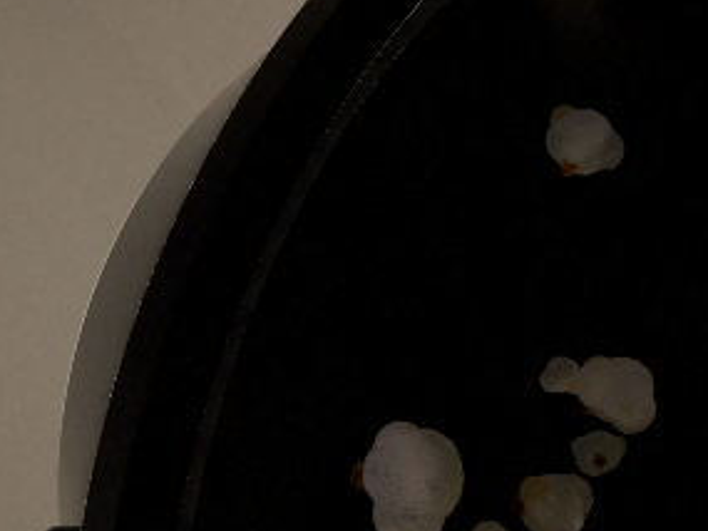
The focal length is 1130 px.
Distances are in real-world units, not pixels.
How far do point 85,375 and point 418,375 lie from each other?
2.96 inches

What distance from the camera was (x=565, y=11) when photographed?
18.9 centimetres

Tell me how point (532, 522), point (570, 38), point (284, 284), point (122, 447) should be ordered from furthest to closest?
1. point (532, 522)
2. point (570, 38)
3. point (284, 284)
4. point (122, 447)

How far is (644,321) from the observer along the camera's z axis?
238 millimetres

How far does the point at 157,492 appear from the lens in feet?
0.321

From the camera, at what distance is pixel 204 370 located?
9.9 centimetres

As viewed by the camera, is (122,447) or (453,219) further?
(453,219)

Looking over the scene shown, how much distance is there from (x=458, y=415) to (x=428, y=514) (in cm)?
2.8

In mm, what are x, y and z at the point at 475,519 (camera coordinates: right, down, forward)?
(23, 49, 218)

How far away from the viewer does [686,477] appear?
23.5cm

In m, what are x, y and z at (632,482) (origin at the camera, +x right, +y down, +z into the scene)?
(0.058, 0.045, 0.239)

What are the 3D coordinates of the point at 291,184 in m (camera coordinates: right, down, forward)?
(-0.006, -0.007, 0.103)

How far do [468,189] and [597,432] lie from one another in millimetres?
66

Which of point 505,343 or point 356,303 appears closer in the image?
point 356,303

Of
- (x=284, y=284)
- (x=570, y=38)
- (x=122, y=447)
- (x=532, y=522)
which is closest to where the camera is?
(x=122, y=447)

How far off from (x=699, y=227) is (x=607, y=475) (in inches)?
2.19

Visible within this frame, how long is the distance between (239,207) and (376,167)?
8.6 centimetres

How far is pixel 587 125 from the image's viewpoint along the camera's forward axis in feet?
0.677

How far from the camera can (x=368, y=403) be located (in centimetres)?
19.1

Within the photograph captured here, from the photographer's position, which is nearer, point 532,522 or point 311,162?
point 311,162

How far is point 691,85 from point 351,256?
0.071 meters

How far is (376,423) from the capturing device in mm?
194

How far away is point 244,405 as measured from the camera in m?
0.172
